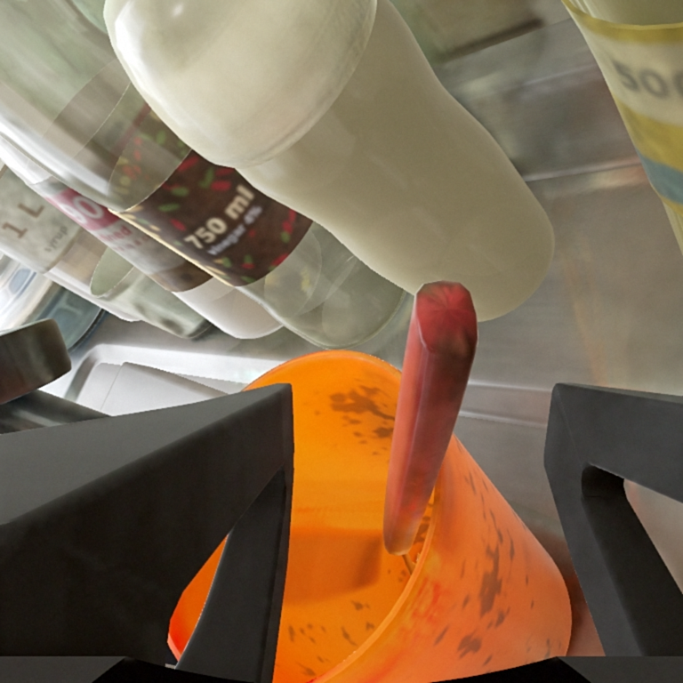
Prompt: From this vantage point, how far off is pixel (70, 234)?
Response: 40.2cm.

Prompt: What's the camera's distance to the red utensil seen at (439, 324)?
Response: 7.3cm.

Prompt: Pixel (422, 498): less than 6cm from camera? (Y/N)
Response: N.

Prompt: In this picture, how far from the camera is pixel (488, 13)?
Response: 24.6cm.

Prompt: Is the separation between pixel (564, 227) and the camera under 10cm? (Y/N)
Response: N.

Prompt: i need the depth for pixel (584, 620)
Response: 19.8cm.

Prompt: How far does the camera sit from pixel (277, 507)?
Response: 8.2cm.

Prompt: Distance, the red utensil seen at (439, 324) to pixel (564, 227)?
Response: 21.0cm.

